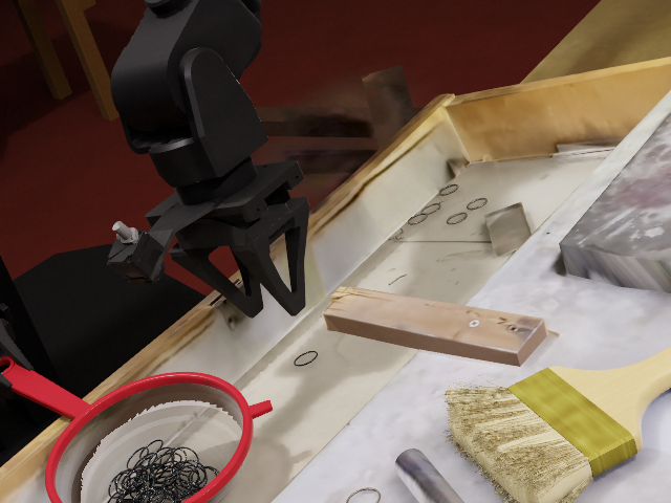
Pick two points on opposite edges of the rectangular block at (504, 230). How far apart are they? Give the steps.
Physical size ≈ 3.1 cm
Endpoints: (489, 236), (528, 223)
Apparent size = √((528 - 489)² + (236 - 223)²) = 41 px
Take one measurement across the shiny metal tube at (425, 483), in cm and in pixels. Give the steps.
Physical size ≈ 1.5 cm
Endpoints: (413, 494), (439, 472)
Apparent size = √((439 - 413)² + (494 - 472)²) = 34 px
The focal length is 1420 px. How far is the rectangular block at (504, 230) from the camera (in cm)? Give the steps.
Depth = focal length × physical size / apparent size = 1420 × 3.1 / 41 = 107.4 cm
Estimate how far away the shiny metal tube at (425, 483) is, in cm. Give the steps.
Depth = focal length × physical size / apparent size = 1420 × 1.5 / 34 = 62.6 cm
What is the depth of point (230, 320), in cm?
104.7
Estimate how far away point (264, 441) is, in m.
0.949
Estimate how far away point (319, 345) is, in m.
1.052
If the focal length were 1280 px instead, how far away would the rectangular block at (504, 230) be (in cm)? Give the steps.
Depth = focal length × physical size / apparent size = 1280 × 3.1 / 41 = 96.8 cm
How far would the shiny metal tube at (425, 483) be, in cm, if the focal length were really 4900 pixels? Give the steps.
Depth = focal length × physical size / apparent size = 4900 × 1.5 / 34 = 216.2 cm
